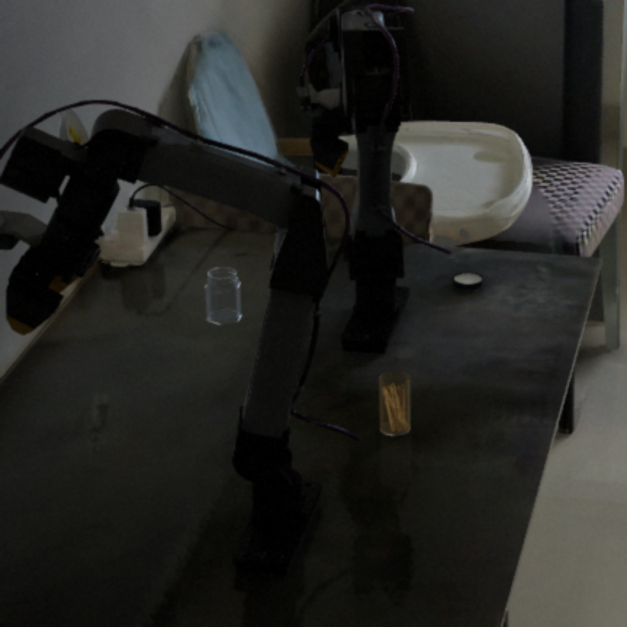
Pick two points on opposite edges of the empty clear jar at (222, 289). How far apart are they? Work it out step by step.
Real size ≈ 8.9 cm
Edges: (222, 267), (222, 324)
Apparent size = 324 - 267 = 57 px
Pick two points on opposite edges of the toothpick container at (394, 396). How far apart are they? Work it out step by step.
Real size ≈ 8.7 cm
Edges: (394, 371), (394, 435)
Apparent size = 435 - 371 = 64 px
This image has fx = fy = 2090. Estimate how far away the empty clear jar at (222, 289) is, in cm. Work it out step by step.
Distance from the camera = focal length · real size / apparent size = 2090 · 8.9 / 57 = 326.3 cm
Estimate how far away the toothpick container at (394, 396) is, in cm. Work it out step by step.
Distance from the camera = focal length · real size / apparent size = 2090 · 8.7 / 64 = 284.1 cm
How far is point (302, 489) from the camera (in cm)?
269.2
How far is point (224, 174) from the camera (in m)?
2.400
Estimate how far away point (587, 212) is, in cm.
437.6
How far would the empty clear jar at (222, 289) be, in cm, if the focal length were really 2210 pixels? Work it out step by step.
Distance from the camera = focal length · real size / apparent size = 2210 · 8.9 / 57 = 345.1 cm
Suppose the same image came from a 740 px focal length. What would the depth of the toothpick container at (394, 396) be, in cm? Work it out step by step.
Distance from the camera = focal length · real size / apparent size = 740 · 8.7 / 64 = 100.6 cm
